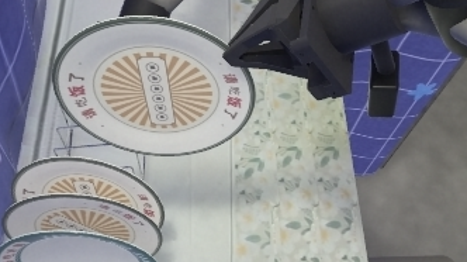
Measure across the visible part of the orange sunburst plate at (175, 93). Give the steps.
True size ≈ 17.8 cm
Edges: (53, 85), (254, 85)
Size in pixels = 254 - 53 = 201 px
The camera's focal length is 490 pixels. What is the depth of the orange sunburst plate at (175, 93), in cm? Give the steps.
Depth = focal length * true size / size in pixels = 490 * 17.8 / 201 = 43.4 cm
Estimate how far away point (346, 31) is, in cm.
33.3
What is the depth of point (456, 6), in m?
0.267
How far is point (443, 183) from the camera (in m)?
1.643
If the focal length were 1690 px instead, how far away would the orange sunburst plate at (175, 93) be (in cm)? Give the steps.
Depth = focal length * true size / size in pixels = 1690 * 17.8 / 201 = 149.7 cm
